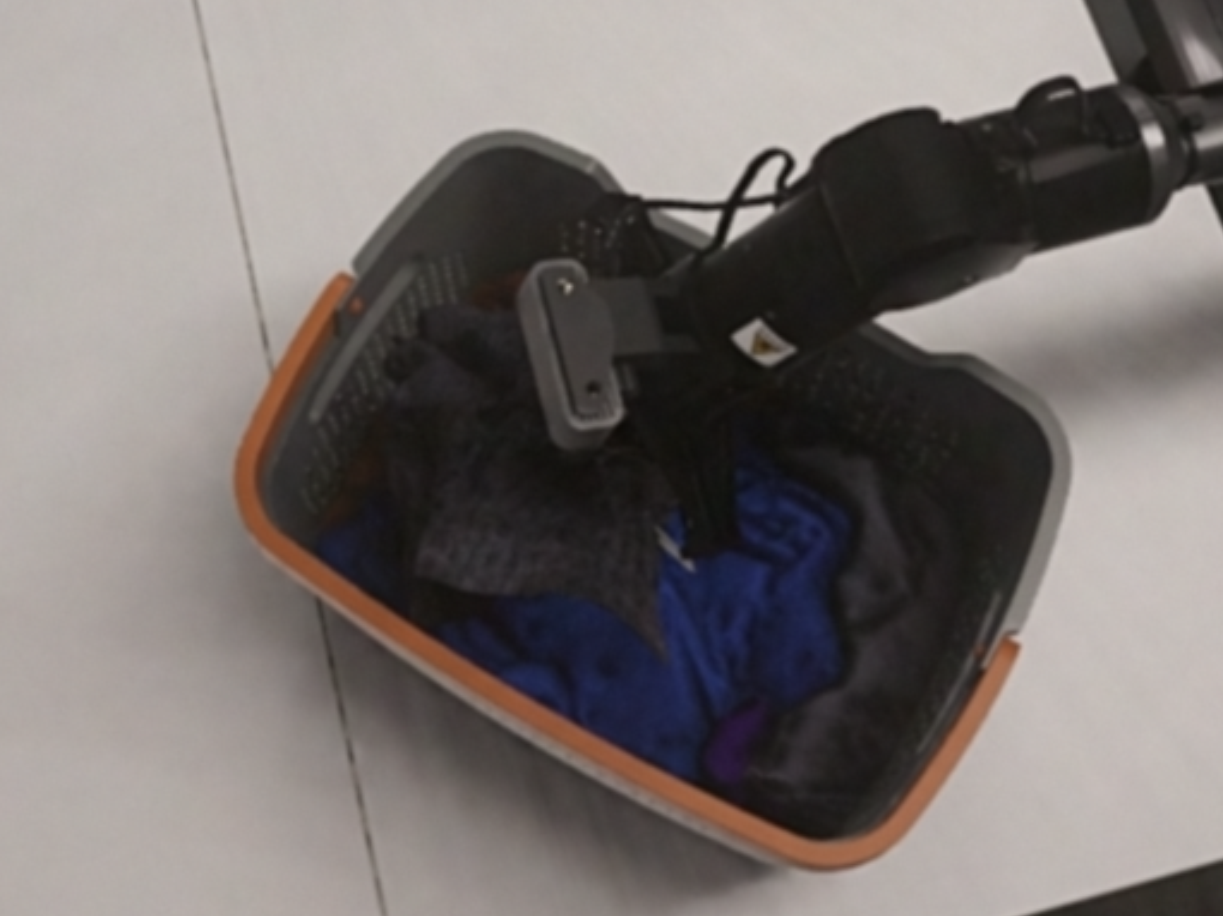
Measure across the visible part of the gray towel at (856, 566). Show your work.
True size ≈ 20.6 cm
Opposite edges: (856, 432), (856, 805)
Apparent size = 805 − 432 = 373 px
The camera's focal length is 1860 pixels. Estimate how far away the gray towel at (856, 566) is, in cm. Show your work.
Depth = focal length × true size / apparent size = 1860 × 20.6 / 373 = 102.7 cm
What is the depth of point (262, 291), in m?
1.152
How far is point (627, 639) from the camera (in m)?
1.012
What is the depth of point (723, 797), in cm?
100.2
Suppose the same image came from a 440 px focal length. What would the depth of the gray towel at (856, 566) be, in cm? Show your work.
Depth = focal length × true size / apparent size = 440 × 20.6 / 373 = 24.3 cm
